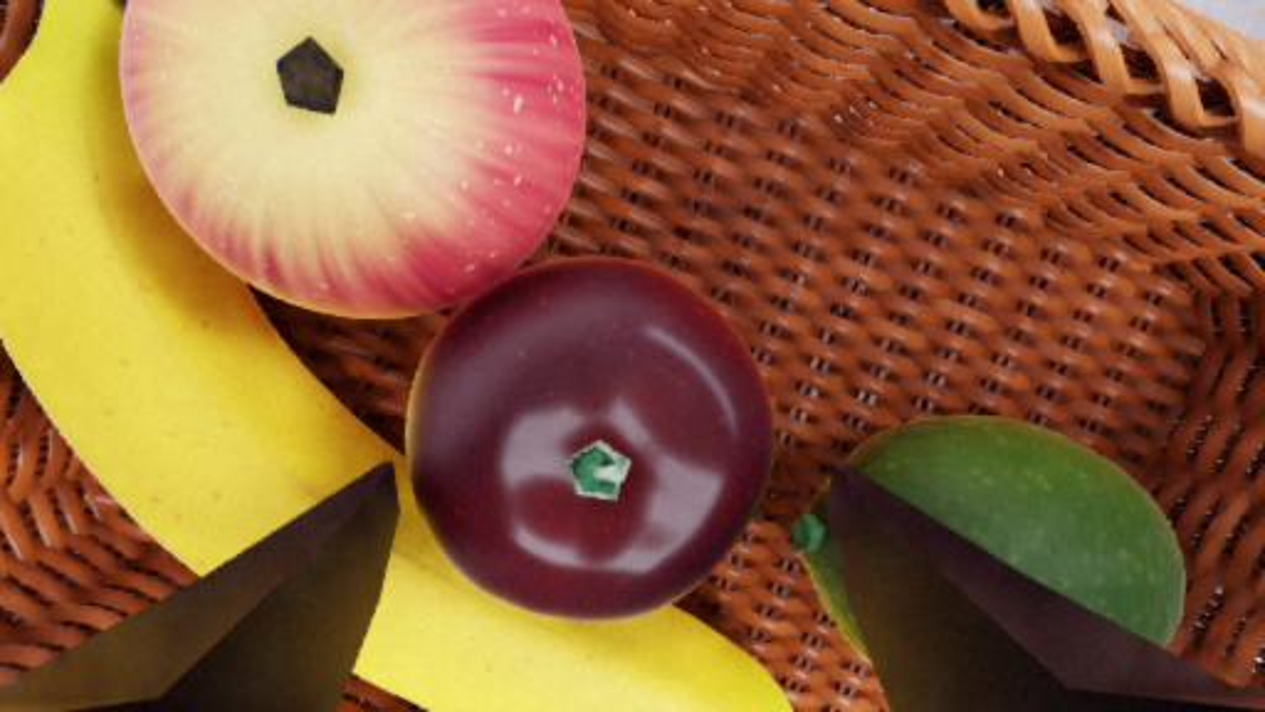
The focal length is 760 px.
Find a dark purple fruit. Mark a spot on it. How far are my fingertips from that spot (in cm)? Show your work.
Where the fingertips would meet: pixel (615, 494), depth ~ 12.8 cm
Dark purple fruit: pixel (529, 399), depth ~ 11.3 cm
Forward = object depth - fingertip depth = 11.3 - 12.8 = -1.5 cm
Right of the fingertips ~ -1.3 cm
Down from the fingertips ~ -1.7 cm
Distance = sqrt(forward**2 + right**2 + down**2) = sqrt((-1.5)**2 + (-1.3)**2 + (-1.7)**2) = 2.6 cm
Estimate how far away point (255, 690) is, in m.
0.08
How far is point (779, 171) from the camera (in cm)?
16.9
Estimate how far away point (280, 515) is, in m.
0.14
